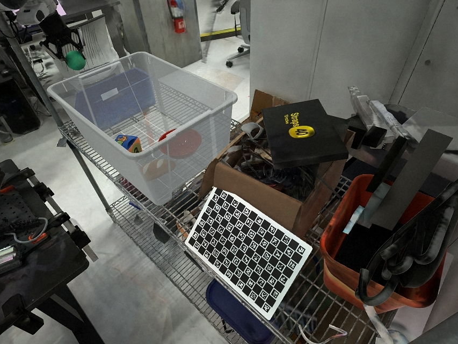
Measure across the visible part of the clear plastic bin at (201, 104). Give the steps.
True span ≈ 42.1 cm
Edge pixels: (100, 155), (183, 68)
Span in pixels = √((183 - 100)² + (155 - 68)²) = 120 px
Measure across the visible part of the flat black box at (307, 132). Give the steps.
True span ≈ 16.7 cm
Edge pixels: (268, 140), (334, 128)
Span in pixels = √((334 - 268)² + (140 - 128)²) = 67 px
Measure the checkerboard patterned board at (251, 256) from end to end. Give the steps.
True span ≈ 29.7 cm
Edge pixels: (197, 219), (291, 284)
Span in pixels = √((291 - 197)² + (284 - 219)²) = 114 px
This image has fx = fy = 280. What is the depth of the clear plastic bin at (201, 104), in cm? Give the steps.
Distance from the camera = focal length × true span / span in pixels = 280 × 42.1 / 120 = 98.2 cm
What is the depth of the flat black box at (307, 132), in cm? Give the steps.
Distance from the camera = focal length × true span / span in pixels = 280 × 16.7 / 67 = 69.8 cm
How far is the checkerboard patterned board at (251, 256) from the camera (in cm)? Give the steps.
Distance from the camera = focal length × true span / span in pixels = 280 × 29.7 / 114 = 72.9 cm
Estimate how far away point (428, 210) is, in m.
0.498
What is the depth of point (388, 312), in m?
1.001
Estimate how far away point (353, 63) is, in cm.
133.1
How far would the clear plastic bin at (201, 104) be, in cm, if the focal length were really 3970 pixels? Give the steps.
Distance from the camera = focal length × true span / span in pixels = 3970 × 42.1 / 120 = 1392.8 cm
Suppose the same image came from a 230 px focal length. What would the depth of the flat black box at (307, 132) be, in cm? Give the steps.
Distance from the camera = focal length × true span / span in pixels = 230 × 16.7 / 67 = 57.3 cm
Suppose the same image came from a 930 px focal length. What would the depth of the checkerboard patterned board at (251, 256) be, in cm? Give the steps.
Distance from the camera = focal length × true span / span in pixels = 930 × 29.7 / 114 = 242.3 cm
